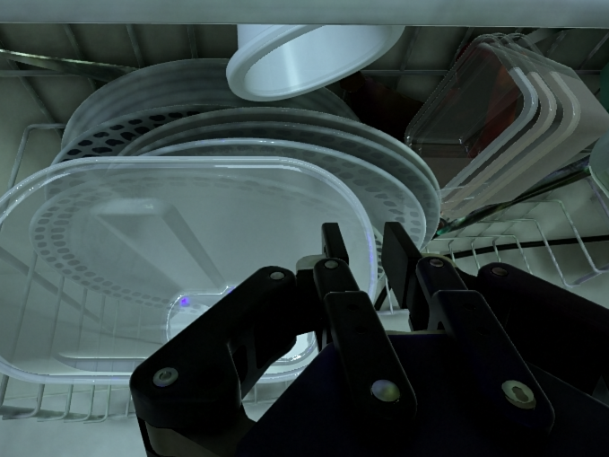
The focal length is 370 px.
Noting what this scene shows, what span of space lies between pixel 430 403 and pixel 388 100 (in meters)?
0.240

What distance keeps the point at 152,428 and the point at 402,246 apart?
10.1 cm

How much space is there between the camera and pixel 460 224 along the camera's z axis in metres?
0.388

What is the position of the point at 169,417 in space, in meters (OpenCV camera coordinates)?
(-0.028, 0.039, 0.077)

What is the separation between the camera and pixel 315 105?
26.2 centimetres

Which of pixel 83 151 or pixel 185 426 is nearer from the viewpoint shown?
pixel 185 426

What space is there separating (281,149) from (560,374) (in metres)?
0.152

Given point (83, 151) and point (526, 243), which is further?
point (526, 243)

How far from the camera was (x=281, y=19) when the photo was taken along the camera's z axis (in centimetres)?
8.8

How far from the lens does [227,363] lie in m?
0.085

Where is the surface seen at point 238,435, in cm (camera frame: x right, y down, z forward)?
(-1.4, 4.3, 7.8)

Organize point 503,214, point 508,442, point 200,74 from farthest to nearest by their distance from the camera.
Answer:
point 503,214, point 200,74, point 508,442

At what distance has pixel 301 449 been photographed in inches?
2.69

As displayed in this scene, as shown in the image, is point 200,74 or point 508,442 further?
point 200,74

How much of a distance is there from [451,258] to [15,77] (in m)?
0.526

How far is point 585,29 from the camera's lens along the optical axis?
0.256m

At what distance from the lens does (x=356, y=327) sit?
0.293 ft

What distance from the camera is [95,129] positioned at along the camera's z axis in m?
0.216

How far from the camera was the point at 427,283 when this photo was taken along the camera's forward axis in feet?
0.380

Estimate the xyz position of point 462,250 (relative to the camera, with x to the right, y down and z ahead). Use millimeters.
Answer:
(240, 33, 574)

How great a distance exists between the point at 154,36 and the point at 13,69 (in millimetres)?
91

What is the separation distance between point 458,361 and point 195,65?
216 mm

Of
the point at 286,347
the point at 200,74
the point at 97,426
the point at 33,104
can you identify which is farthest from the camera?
the point at 97,426
